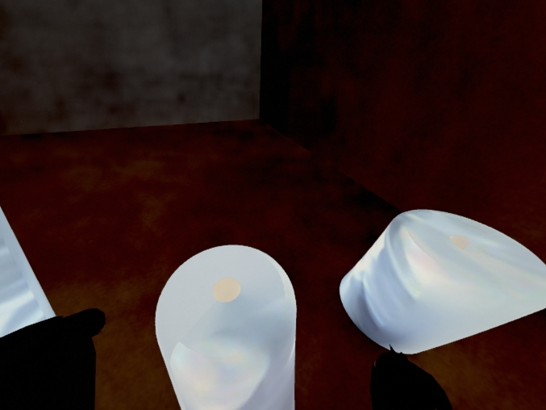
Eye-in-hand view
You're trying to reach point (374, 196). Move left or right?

right

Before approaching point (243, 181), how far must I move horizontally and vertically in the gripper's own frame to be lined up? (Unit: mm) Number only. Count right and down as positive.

-6, -109

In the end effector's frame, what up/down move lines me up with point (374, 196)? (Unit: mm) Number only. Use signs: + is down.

-82

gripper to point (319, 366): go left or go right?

right

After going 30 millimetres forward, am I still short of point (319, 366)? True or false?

true

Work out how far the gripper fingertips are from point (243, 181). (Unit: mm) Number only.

274

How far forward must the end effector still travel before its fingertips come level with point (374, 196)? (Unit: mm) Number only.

213

